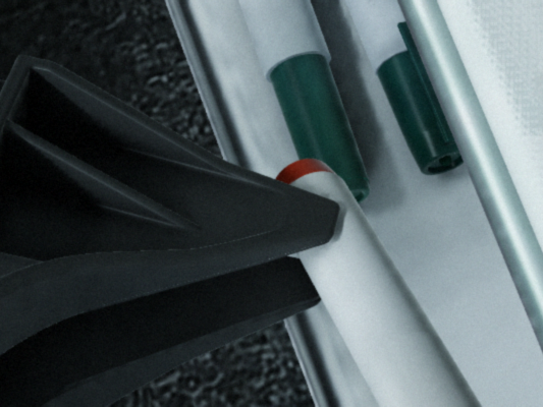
Query: The spot at column 188, row 369 further away than the spot at column 326, row 251? Answer in JSON.
Result: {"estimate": true}
Query: Which is the more faraway one, the spot at column 261, row 281 or the spot at column 164, row 103? Answer in JSON.
Result: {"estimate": "spot at column 164, row 103"}
Query: What depth does the camera see the spot at column 263, row 242 at? Give it in cm. Answer in JSON.
Result: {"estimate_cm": 48.6}
